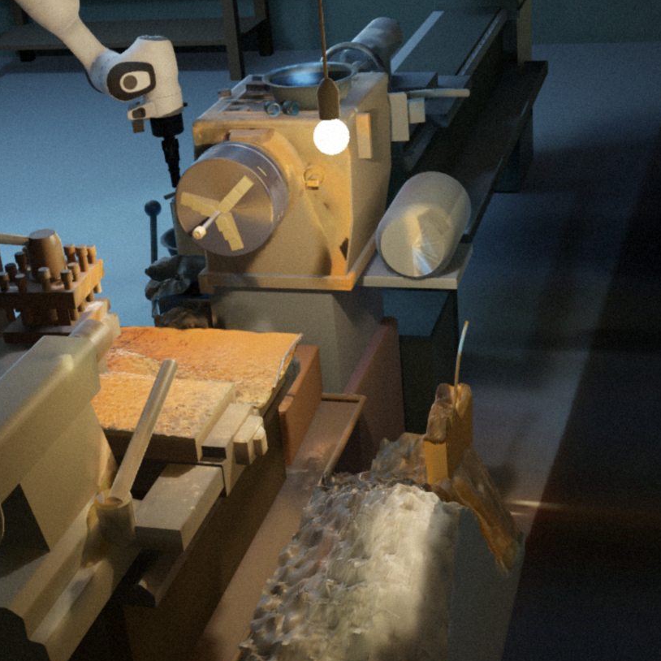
Could you work out the distance between the tailstock locking lever located at [148, 422] and the lathe tool post located at [53, 305]? Answer: ~29 centimeters
Is the gap between the camera and the lathe tool post located at [53, 305] smaller than 270 centimeters? Reply YES or NO. Answer: YES
Guess how far the tailstock locking lever located at [148, 422] is from the lens. Answer: Depth: 191 centimeters.
Tell me how far into the scene pixel [218, 216] sits, measured from the camera. Answer: It's roughly 248 centimeters from the lens.
Is pixel [243, 365] or is pixel [92, 343] the farther one from the camera? Answer: My answer is pixel [243, 365].
I want to know how far pixel [263, 231] is from the camera. Answer: I'd estimate 250 centimeters.
Please tell me the depth of pixel [26, 278] as seen from the camera. Answer: It's 206 centimeters away.
camera to pixel [352, 554] distance pls Answer: Somewhere near 212 centimeters.
